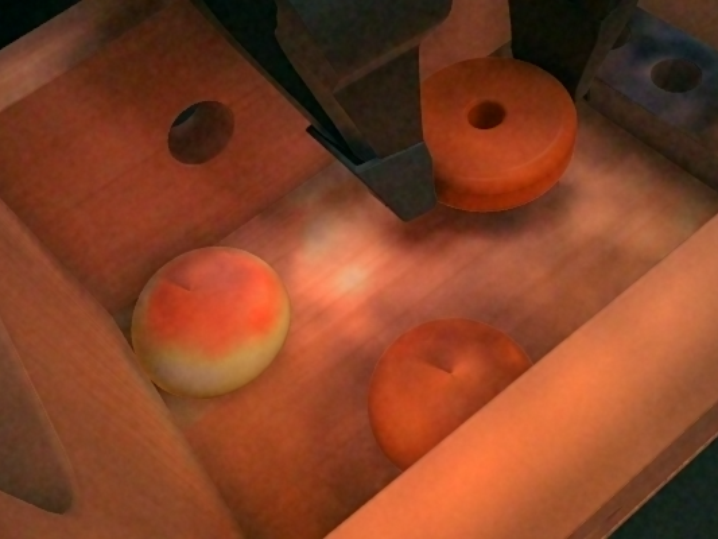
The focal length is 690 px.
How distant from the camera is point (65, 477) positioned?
0.206 feet

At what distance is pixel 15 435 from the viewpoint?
0.217 ft

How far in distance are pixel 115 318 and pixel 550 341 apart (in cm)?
10.2

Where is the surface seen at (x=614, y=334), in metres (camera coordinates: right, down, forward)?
(0.029, 0.007, 0.078)

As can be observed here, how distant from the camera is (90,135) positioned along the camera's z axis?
13.0cm

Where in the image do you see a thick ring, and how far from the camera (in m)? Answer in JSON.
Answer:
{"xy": [480, 108], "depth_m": 0.148}

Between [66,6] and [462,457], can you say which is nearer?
[462,457]

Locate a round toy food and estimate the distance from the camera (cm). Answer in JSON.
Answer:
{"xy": [185, 315], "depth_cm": 14.7}

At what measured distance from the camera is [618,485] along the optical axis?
7.0 centimetres

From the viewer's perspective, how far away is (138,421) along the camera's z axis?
0.360ft

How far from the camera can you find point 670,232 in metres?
0.16

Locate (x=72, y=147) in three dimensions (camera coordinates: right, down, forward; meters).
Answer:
(-0.054, -0.023, 0.130)

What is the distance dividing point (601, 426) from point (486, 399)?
0.06 m

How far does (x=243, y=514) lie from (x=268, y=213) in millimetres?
74

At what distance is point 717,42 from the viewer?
0.598 feet

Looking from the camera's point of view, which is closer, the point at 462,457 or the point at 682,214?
the point at 462,457

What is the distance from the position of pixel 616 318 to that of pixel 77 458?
59 millimetres

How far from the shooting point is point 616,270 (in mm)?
153

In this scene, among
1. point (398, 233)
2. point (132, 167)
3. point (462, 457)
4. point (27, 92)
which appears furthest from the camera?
point (398, 233)
